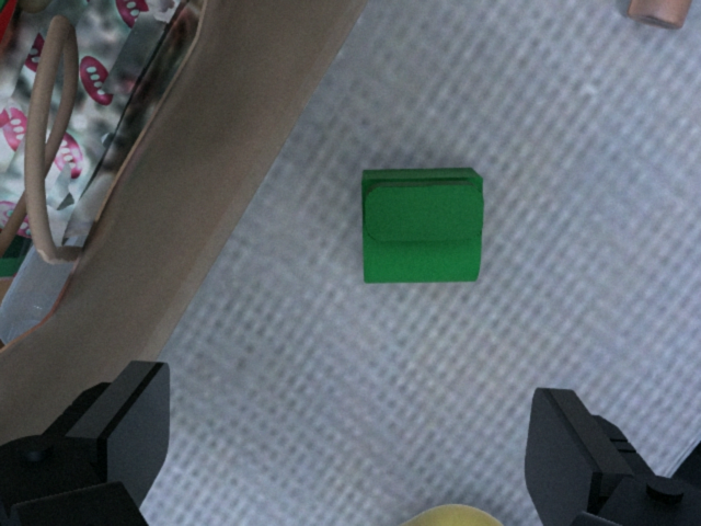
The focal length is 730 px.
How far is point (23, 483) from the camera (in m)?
0.097
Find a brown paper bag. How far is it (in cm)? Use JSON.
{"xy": [220, 157], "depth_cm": 22.6}
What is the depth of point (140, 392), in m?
0.130
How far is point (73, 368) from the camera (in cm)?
22.9
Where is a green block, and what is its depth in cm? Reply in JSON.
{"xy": [412, 213], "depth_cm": 36.1}
